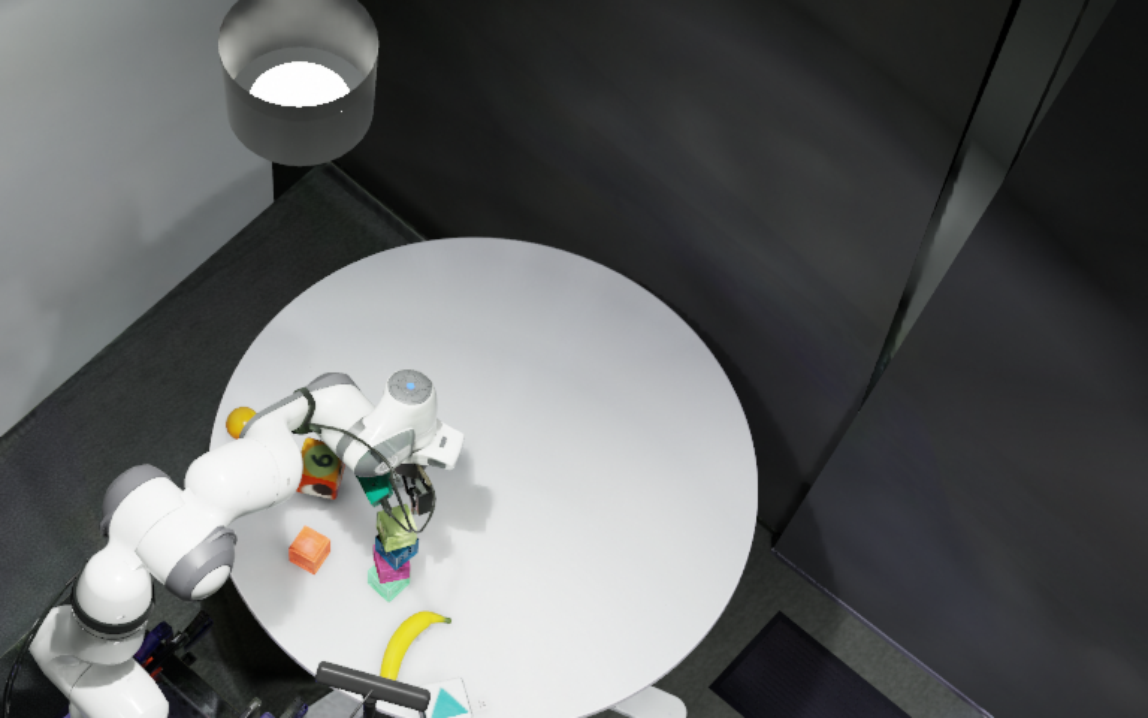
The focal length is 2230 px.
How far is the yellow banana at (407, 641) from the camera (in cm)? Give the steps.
Physical size: about 14.4 cm
Endpoints: (379, 671), (435, 613)
Size in pixels = sqrt((435 - 379)^2 + (671 - 613)^2) = 81 px
Depth = focal length * physical size / size in pixels = 2230 * 14.4 / 81 = 396.4 cm
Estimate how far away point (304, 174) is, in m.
5.20
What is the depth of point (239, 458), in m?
3.18
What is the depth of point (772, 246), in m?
4.11
